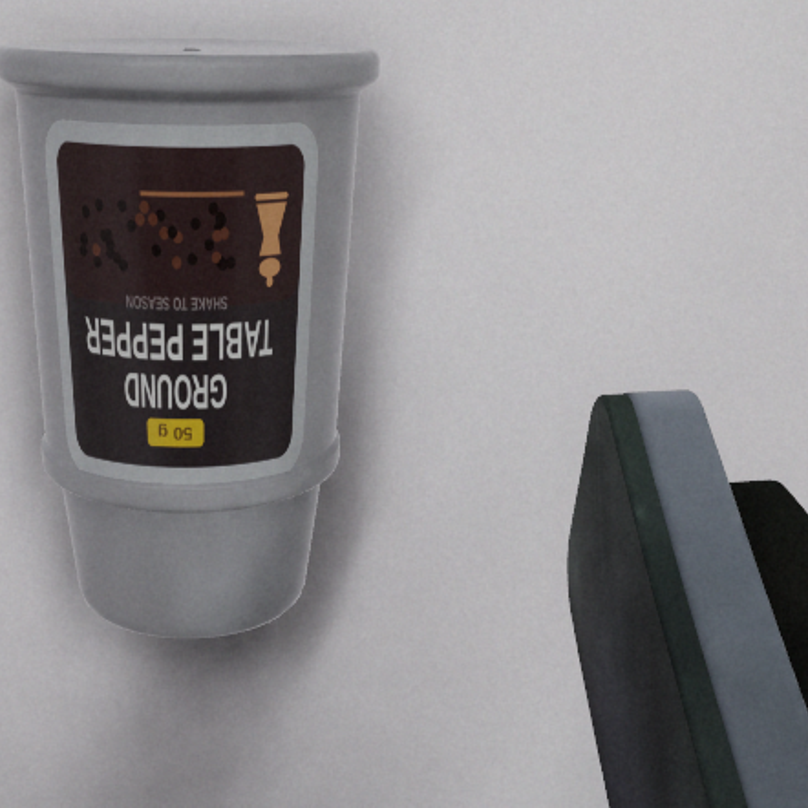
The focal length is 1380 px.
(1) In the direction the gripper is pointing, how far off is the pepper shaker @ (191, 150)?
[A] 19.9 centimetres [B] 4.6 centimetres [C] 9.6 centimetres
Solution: [B] 4.6 centimetres
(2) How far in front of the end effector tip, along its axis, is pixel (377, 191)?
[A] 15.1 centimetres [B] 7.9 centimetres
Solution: [B] 7.9 centimetres
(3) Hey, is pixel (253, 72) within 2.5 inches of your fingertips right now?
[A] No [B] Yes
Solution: [B] Yes
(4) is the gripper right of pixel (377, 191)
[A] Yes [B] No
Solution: [B] No
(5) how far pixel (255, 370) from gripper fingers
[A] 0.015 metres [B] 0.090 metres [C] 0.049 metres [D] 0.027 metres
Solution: [C] 0.049 metres
